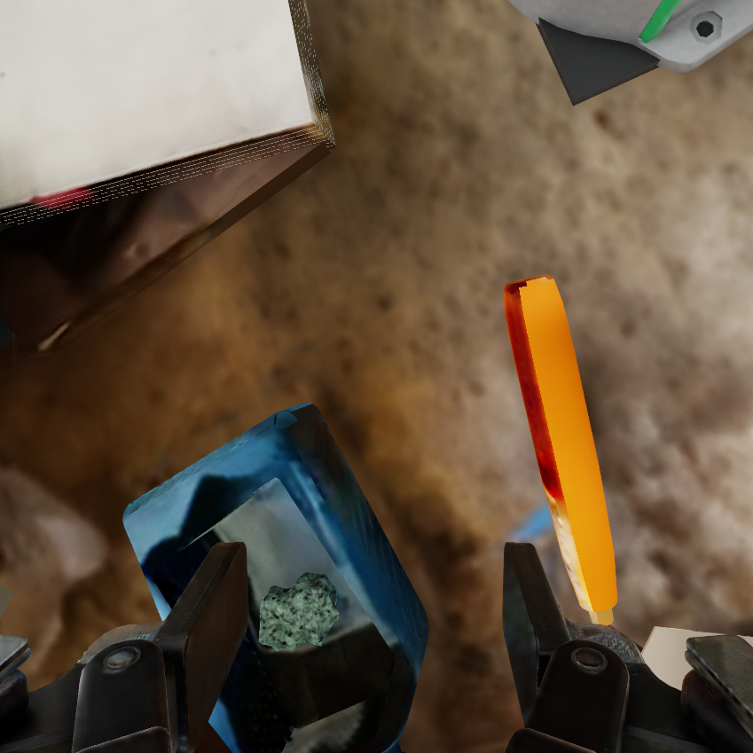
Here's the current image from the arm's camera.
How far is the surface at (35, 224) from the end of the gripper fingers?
Around 11.9 in, I'd say.

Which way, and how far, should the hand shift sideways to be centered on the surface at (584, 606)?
For the surface at (584, 606): 3.6 in to the right.

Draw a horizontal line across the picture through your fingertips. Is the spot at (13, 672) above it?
No.

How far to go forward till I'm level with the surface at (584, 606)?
5.6 in more.

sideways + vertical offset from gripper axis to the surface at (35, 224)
The sideways and vertical offset from the gripper's axis to the surface at (35, 224) is 8.0 in to the left and 3.4 in up.

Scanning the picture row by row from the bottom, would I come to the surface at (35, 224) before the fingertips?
No.

